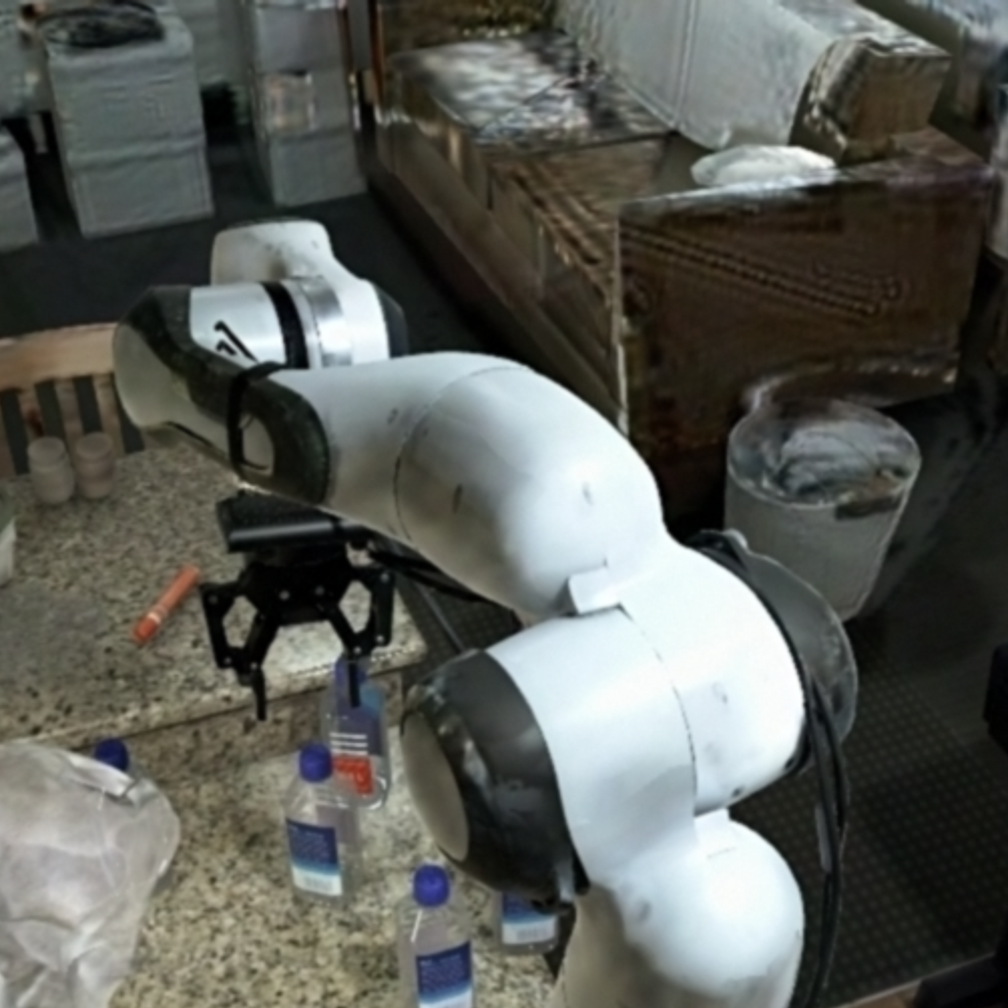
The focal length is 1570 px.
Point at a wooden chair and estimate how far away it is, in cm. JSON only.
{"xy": [15, 360], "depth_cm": 198.4}
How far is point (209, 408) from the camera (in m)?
0.871
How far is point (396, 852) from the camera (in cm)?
158.5
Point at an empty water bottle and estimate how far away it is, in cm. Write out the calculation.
Position in the image: (446, 968)
Edge pixels: (397, 964), (473, 958)
Apparent span = √((473 − 397)² + (964 − 958)²) = 76 px
Real span ≈ 6.9 cm
Depth = focal length × real span ÷ apparent span = 1570 × 6.9 ÷ 76 = 142.5 cm
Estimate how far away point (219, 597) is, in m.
1.107
